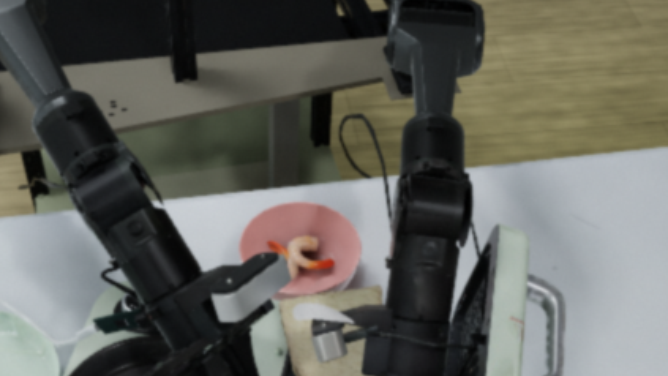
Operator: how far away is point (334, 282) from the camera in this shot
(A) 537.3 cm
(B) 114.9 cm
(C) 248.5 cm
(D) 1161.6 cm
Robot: B
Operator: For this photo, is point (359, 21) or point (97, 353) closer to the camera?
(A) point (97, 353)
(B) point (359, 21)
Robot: A
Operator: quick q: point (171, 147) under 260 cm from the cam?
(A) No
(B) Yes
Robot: B
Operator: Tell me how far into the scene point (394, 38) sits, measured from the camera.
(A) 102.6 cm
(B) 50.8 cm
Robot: A
